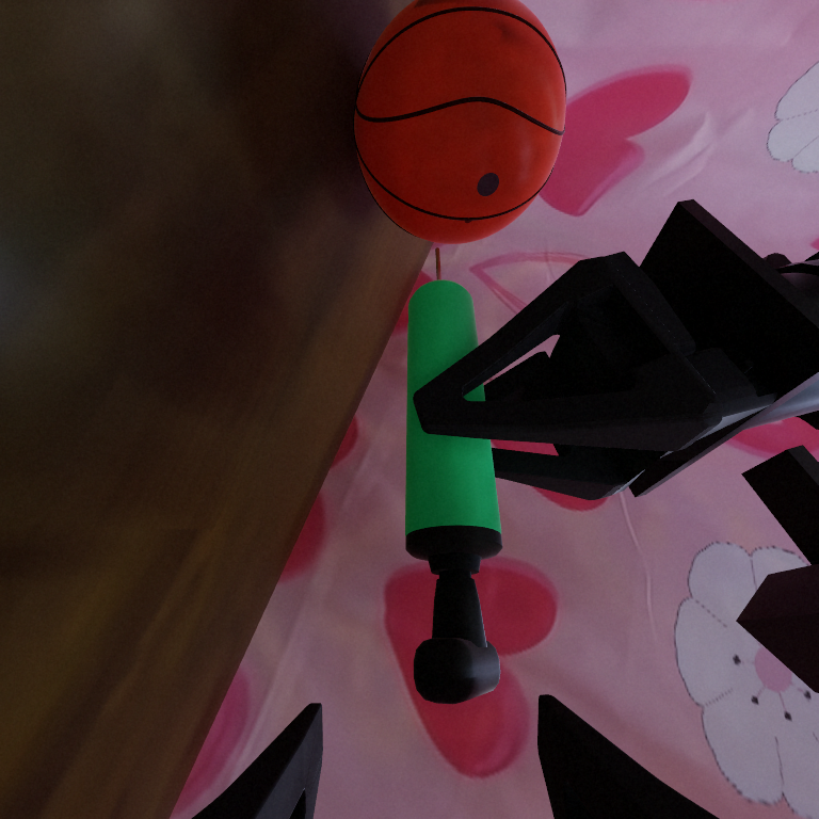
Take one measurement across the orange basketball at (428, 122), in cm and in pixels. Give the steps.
Actual size: about 11.7 cm
Edge pixels: (353, 122), (564, 122)
Size in the image = 564 - 353 = 211 px
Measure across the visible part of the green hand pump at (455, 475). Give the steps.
Actual size: about 2.8 cm
Edge pixels: (406, 475), (494, 475)
Size in the image = 494 - 406 = 88 px
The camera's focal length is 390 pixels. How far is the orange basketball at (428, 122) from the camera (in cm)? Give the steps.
Depth = focal length * actual size / size in the image = 390 * 11.7 / 211 = 21.6 cm
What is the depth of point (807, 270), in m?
0.146
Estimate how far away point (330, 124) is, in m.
0.223
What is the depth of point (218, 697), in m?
0.291
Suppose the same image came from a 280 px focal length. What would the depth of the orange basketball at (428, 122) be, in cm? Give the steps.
Depth = focal length * actual size / size in the image = 280 * 11.7 / 211 = 15.5 cm
